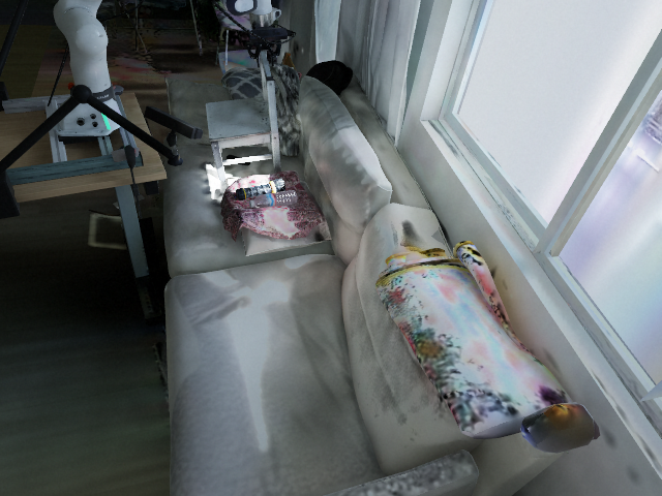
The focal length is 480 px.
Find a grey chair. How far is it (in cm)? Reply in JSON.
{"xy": [237, 129], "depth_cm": 204.2}
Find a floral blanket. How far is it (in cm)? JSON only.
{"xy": [474, 370], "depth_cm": 114.0}
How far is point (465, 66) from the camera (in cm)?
170.0
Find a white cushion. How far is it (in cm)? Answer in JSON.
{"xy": [263, 243], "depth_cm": 179.0}
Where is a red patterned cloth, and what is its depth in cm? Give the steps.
Location: (282, 225)
Endpoints: (220, 214), (312, 202)
Span in pixels = √((312 − 220)² + (214 − 202)²) = 93 px
Physical span ≈ 37.6 cm
Depth = focal length × physical span ÷ span in pixels = 480 × 37.6 ÷ 93 = 194.1 cm
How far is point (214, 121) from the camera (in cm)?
207.6
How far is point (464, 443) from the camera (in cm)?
122.9
